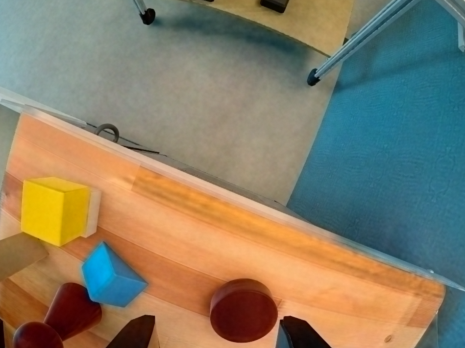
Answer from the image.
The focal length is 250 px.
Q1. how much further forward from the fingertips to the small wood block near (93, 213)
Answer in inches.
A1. 1.6 in

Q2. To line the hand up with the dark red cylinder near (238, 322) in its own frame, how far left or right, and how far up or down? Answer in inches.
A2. 0.5 in right, 0.6 in down

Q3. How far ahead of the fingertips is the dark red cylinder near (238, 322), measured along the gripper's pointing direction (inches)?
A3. 1.3 in

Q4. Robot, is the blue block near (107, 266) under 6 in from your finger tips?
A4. yes

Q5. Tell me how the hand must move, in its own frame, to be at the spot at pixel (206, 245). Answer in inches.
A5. 0.3 in left, 1.2 in up, 2.0 in forward

